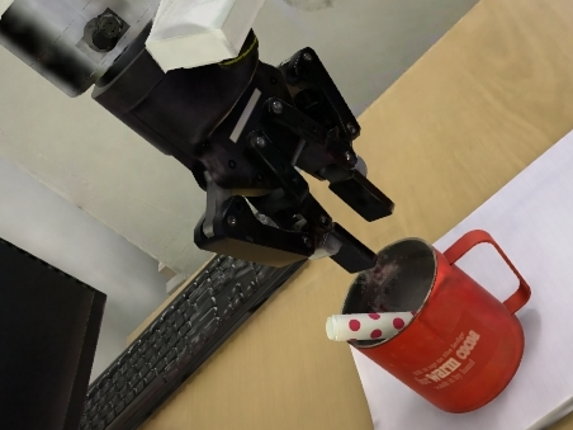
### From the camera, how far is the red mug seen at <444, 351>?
18.2 inches

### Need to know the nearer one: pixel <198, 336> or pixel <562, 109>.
Pixel <562, 109>

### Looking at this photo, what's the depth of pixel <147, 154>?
44.2 inches

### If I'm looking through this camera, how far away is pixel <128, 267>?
53.4 inches

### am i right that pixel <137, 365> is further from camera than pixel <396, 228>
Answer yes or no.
Yes

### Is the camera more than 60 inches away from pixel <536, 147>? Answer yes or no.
No

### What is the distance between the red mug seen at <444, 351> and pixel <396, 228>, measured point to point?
10.4 inches

